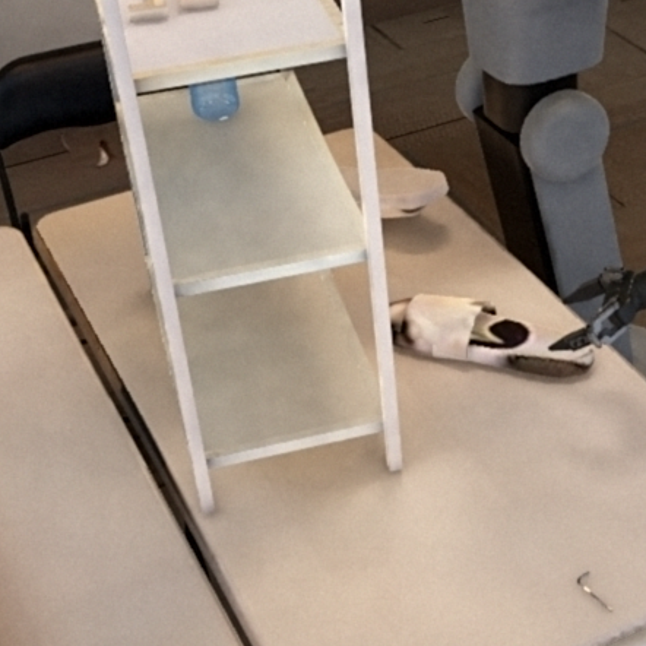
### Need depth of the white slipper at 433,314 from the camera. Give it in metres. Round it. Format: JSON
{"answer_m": 2.0}

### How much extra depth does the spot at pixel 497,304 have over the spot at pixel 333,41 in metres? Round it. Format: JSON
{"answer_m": 0.6}

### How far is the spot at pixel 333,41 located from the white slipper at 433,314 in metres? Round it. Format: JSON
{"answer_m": 0.6}

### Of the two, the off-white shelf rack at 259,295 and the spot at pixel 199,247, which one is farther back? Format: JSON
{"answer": "off-white shelf rack at 259,295"}

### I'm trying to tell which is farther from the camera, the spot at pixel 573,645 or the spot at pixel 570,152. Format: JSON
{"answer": "spot at pixel 570,152"}

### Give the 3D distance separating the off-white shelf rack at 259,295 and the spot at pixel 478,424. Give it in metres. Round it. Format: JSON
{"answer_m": 0.4}

